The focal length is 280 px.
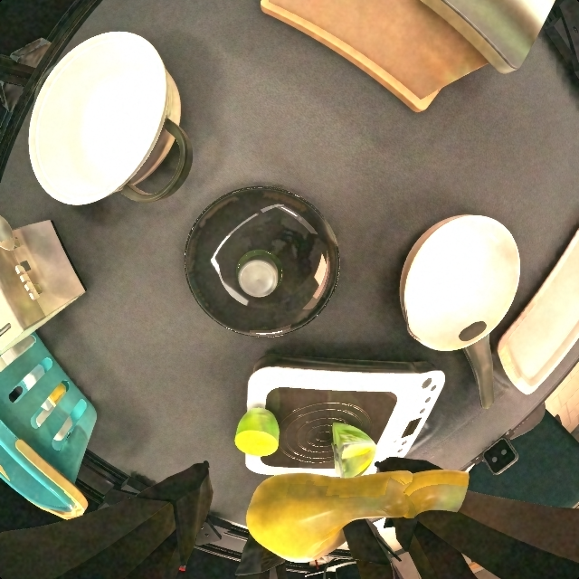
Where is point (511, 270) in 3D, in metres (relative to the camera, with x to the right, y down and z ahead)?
(0.189, -0.017, 0.187)

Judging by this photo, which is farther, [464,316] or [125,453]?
[125,453]

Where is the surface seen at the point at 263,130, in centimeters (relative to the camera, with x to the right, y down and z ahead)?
(-1.8, -11.1, 17.5)

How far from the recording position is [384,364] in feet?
0.729

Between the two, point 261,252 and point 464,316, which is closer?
point 261,252

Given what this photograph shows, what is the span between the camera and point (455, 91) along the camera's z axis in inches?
6.22

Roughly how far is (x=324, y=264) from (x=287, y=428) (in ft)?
0.471

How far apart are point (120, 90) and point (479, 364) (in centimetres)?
37.9

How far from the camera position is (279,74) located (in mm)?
159

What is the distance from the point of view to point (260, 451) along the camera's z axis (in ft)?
0.634

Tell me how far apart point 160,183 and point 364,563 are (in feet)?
0.791

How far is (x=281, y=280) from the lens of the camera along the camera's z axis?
0.633 ft

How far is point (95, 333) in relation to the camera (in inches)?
9.11

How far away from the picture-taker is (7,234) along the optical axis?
0.110 metres

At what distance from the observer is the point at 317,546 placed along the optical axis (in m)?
0.051

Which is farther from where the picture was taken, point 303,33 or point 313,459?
point 313,459

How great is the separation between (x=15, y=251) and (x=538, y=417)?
904mm
